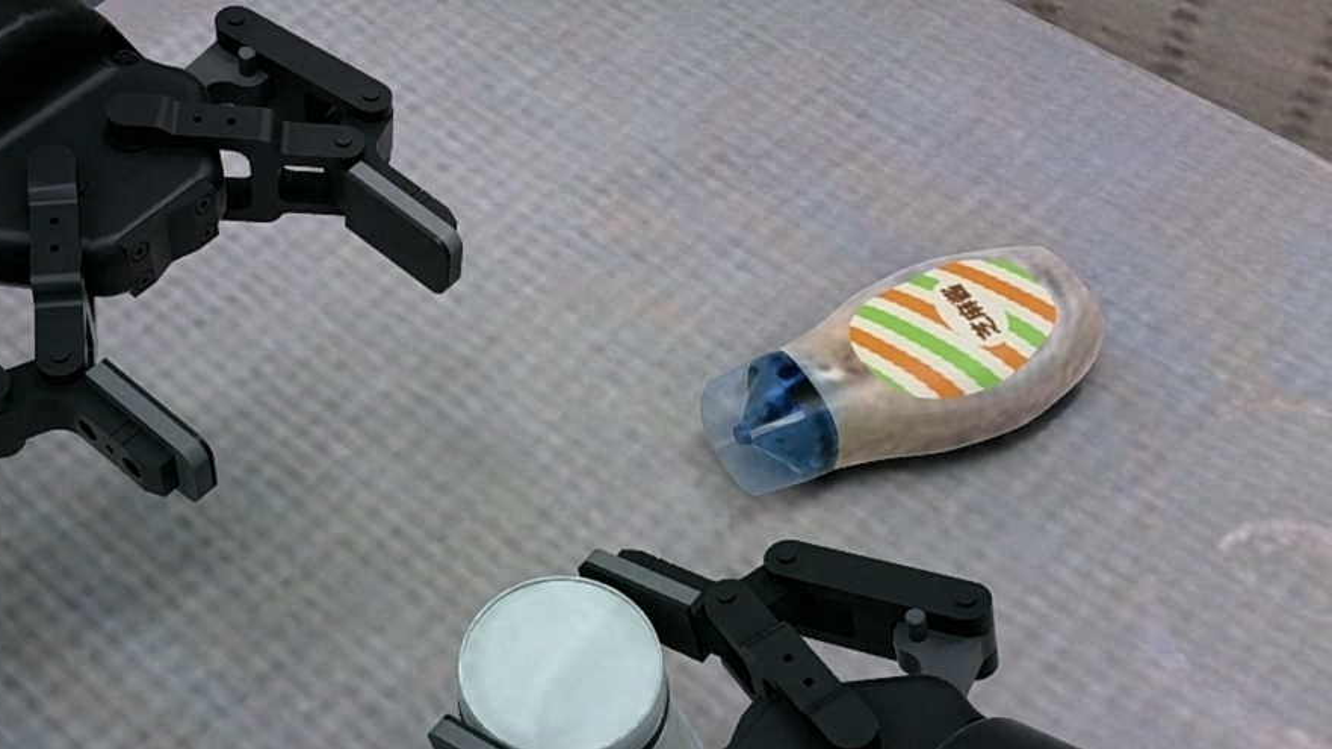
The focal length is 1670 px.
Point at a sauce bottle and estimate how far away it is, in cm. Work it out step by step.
Pixel: (942, 380)
Opposite edges: (899, 271), (976, 441)
Size in pixels = √((976 − 899)² + (441 − 271)²) = 187 px
Real size ≈ 7.0 cm
Distance = focal length × real size / size in pixels = 1670 × 7.0 / 187 = 62.5 cm
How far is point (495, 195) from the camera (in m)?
0.679
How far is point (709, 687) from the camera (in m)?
0.542
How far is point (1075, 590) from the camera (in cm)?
56.3
